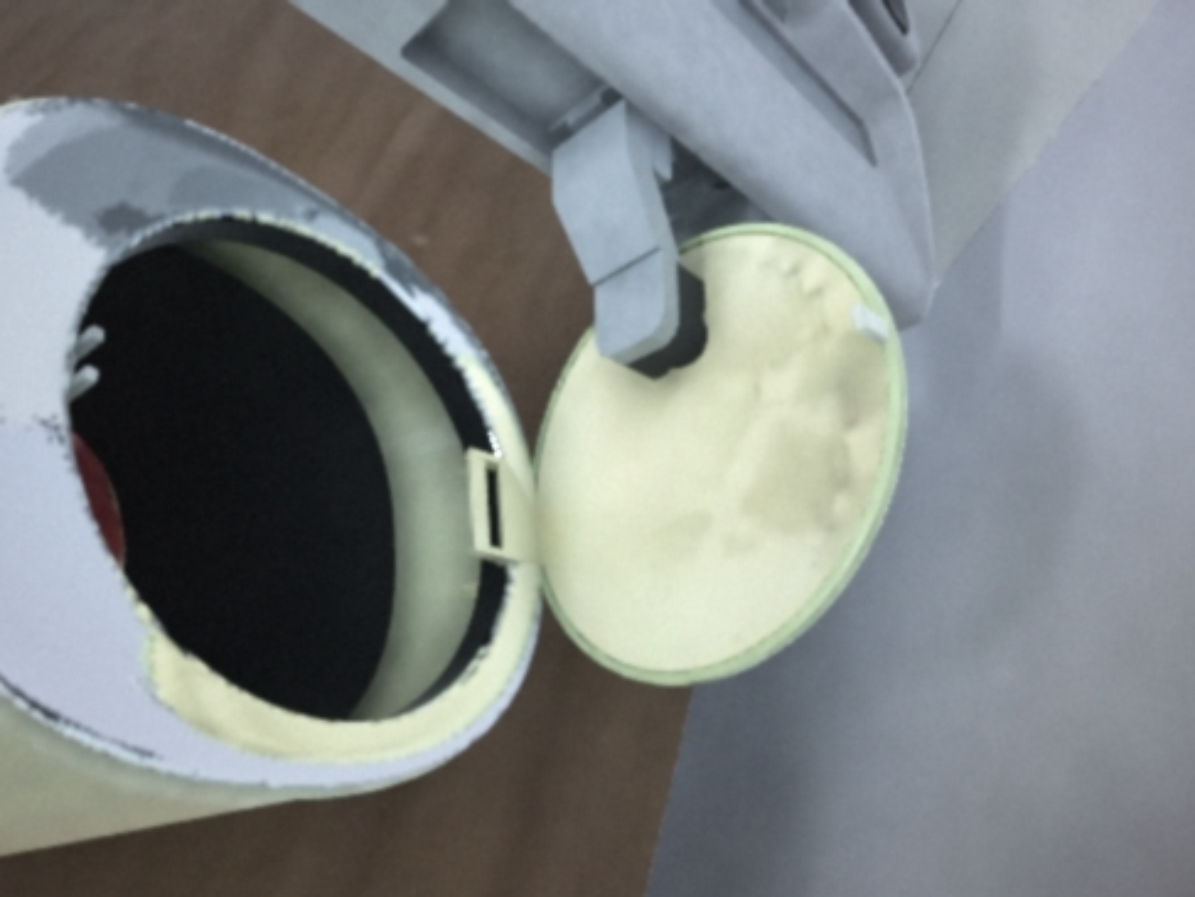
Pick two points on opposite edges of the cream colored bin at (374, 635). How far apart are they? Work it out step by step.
Real span ≈ 11.8 cm
Edges: (259, 155), (374, 788)
Span in pixels = √((374 - 259)² + (788 - 155)²) = 643 px
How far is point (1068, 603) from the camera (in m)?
0.20
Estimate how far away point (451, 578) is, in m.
0.20
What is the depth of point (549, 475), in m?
0.20
